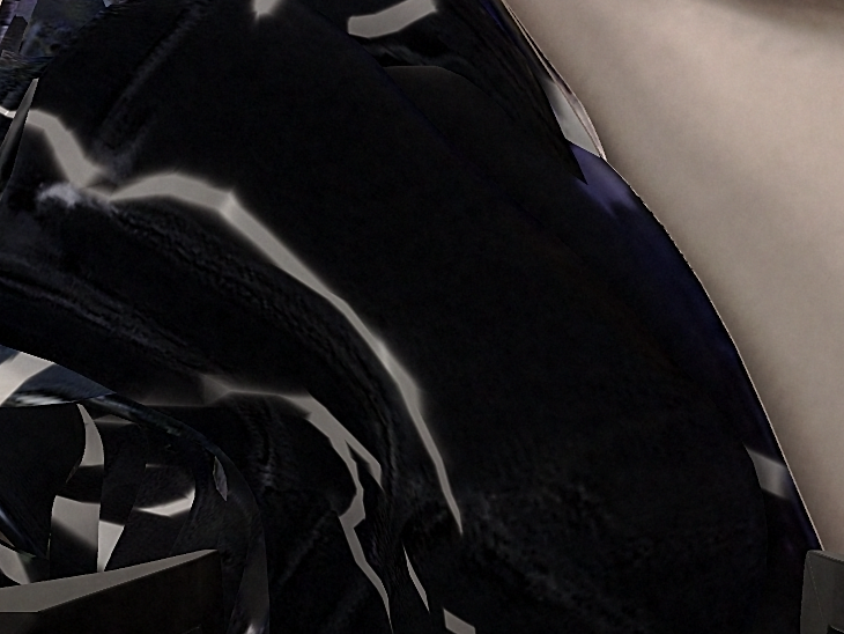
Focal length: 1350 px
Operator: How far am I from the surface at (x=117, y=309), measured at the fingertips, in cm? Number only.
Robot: 7.8
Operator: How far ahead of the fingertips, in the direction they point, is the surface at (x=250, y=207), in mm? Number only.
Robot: 25
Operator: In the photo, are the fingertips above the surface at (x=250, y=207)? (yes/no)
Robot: No
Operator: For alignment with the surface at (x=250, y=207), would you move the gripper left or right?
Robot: left
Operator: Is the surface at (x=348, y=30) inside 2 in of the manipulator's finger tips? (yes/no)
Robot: No
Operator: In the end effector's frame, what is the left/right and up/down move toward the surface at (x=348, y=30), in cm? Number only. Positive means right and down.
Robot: -2.9, -7.9
